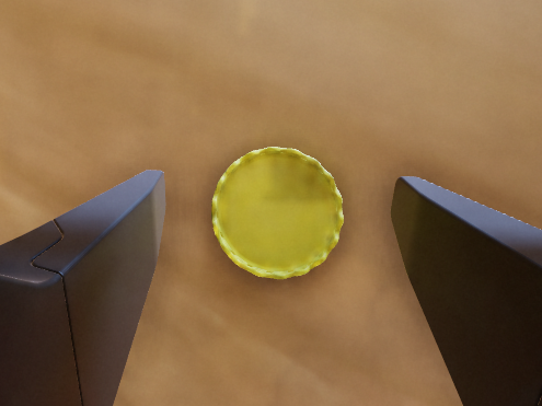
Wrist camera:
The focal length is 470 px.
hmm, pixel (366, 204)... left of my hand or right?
Right
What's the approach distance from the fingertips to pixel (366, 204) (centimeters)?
About 1.1 centimeters
